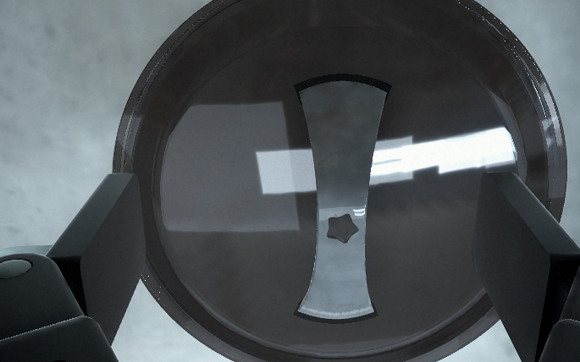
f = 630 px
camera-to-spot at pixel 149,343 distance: 0.181 m.
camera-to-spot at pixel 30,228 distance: 0.169 m.
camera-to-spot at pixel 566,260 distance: 0.094 m.
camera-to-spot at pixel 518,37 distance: 0.148 m.
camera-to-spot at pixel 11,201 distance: 0.166 m.
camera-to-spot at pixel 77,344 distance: 0.065 m.
